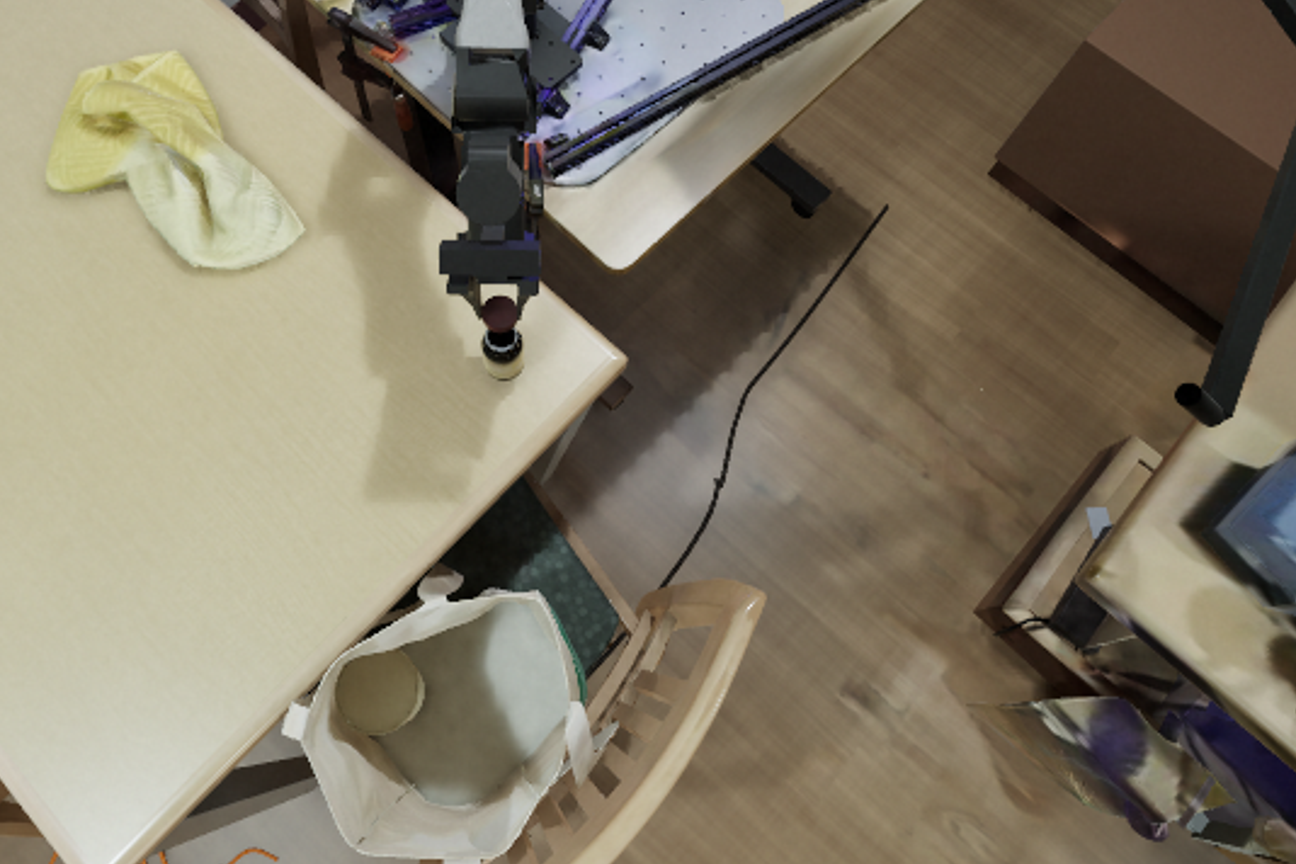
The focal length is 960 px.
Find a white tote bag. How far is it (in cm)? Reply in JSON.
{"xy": [508, 673], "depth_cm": 128.6}
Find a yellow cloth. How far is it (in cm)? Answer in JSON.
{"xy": [115, 137], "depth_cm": 119.1}
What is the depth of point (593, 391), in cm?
113.1
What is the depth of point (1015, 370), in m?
1.99
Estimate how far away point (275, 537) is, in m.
1.05
